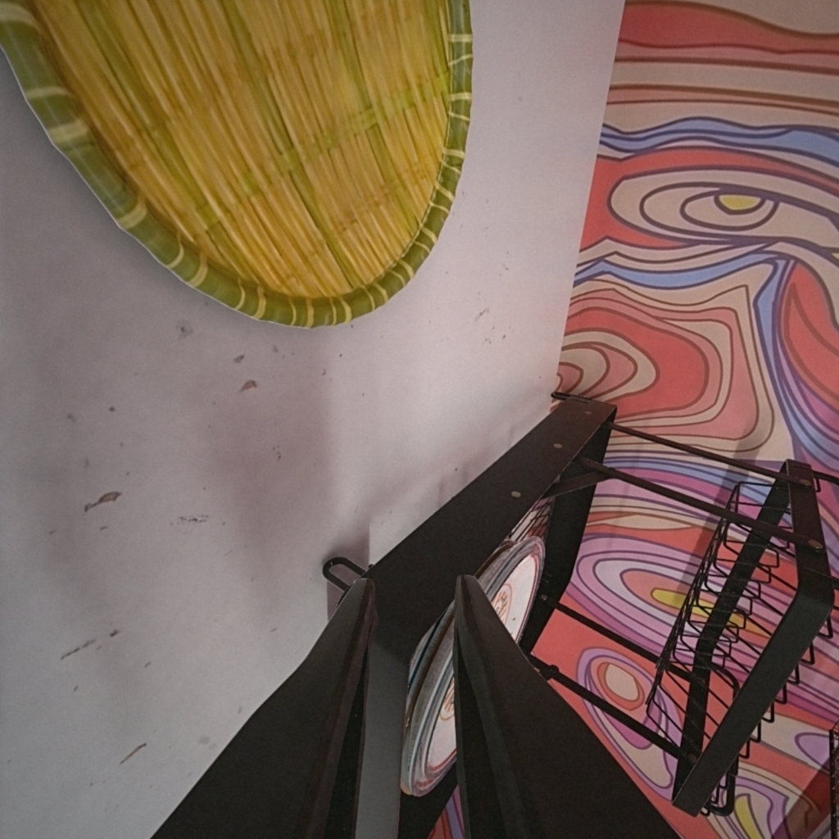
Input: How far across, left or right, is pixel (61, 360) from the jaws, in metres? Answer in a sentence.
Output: The lateral shift required before the jaws line up with pixel (61, 360) is 0.102 m to the left.
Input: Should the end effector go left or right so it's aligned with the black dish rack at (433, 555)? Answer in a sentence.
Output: Compared with the jaws, the black dish rack at (433, 555) is off to the right.
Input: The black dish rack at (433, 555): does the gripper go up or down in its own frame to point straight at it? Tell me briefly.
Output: Move down.
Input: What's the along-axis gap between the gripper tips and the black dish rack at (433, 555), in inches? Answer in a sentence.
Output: The axial distance from the jaws to the black dish rack at (433, 555) is 4.5 in.
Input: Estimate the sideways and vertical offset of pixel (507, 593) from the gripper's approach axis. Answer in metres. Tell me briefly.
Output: Shift 0.077 m to the right and 0.208 m down.
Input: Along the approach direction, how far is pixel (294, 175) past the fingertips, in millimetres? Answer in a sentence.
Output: Pixel (294, 175) lies ahead of the gripper tips, along the gripper axis, by 103 mm.
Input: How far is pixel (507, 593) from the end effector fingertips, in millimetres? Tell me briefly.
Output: Right now, pixel (507, 593) is 287 mm from the gripper tips.
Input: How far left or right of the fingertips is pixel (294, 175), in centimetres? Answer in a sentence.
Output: Laterally, pixel (294, 175) lies away from the gripper tips by 4.5 cm to the left.
